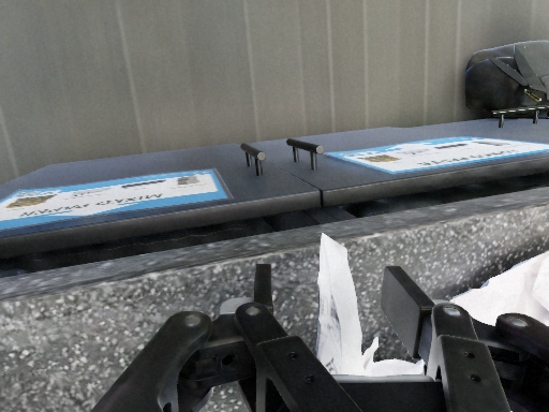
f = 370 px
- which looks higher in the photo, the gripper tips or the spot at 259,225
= the spot at 259,225
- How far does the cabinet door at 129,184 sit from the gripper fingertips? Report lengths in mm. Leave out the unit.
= 425
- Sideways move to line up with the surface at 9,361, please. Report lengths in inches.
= left 6.1
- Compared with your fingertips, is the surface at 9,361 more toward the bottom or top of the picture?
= bottom
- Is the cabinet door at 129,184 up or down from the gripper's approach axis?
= down
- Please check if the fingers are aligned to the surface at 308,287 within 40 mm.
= yes
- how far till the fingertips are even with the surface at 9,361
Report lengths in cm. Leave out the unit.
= 0.6
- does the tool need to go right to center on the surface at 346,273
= yes
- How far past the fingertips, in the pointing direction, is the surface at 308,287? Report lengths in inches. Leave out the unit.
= 1.5
